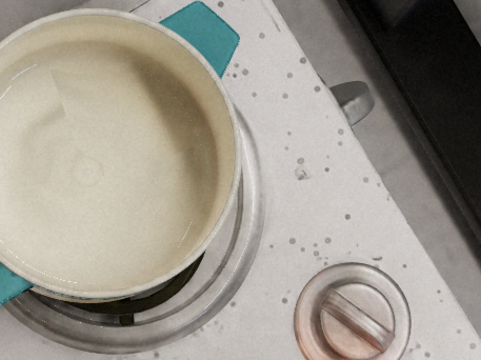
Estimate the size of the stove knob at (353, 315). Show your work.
Real size ~ 3.6 cm
Opposite edges: (343, 284), (369, 359)
Size in pixels = sqrt((369 - 343)**2 + (359 - 284)**2) = 79 px
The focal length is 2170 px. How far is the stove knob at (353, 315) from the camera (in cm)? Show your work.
Distance from the camera = focal length * real size / size in pixels = 2170 * 3.6 / 79 = 98.9 cm
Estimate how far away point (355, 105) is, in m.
1.040
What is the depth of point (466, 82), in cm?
155.6
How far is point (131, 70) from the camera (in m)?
0.979
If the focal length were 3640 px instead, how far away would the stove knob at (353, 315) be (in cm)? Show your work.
Distance from the camera = focal length * real size / size in pixels = 3640 * 3.6 / 79 = 165.9 cm
